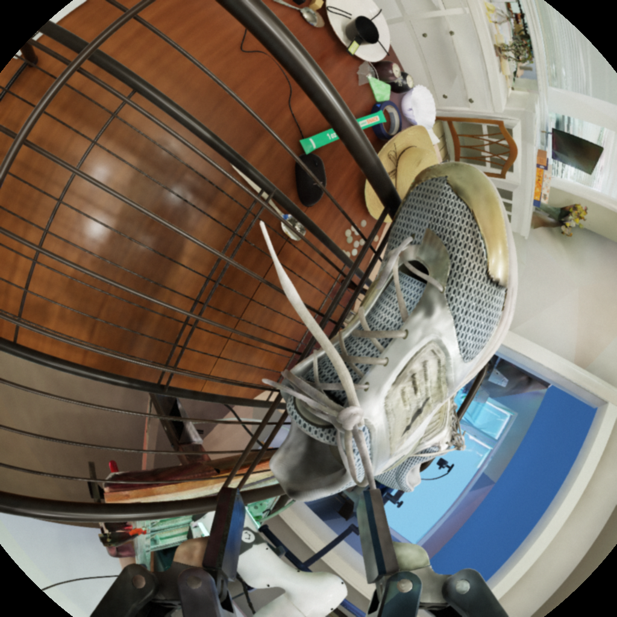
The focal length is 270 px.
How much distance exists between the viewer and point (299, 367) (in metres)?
0.144

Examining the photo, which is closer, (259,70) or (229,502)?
(229,502)

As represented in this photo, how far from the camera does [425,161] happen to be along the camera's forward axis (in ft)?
1.705

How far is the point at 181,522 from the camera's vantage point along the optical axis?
1.520ft

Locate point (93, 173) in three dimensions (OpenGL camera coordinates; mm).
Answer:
(-289, 182, -245)

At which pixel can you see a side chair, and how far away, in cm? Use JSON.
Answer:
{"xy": [440, 129], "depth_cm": 127.7}

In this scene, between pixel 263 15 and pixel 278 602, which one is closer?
pixel 263 15

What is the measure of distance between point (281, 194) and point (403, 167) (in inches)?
15.62

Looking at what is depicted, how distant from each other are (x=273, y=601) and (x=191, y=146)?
0.765 meters

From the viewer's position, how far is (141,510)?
4.83 inches

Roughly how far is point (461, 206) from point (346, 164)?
493 millimetres

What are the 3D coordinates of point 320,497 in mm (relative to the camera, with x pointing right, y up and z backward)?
(8, -134, -157)

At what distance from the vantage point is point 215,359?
1.682ft

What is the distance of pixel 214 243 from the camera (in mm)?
420

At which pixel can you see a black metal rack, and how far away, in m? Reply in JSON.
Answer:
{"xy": [322, 98], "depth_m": 0.103}

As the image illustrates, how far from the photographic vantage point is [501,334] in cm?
13.9

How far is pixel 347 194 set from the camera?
0.577 m

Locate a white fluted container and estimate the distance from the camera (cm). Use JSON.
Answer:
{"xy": [417, 108], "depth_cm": 60.7}

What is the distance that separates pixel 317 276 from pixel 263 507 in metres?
0.776

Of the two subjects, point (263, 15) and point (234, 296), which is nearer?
point (263, 15)
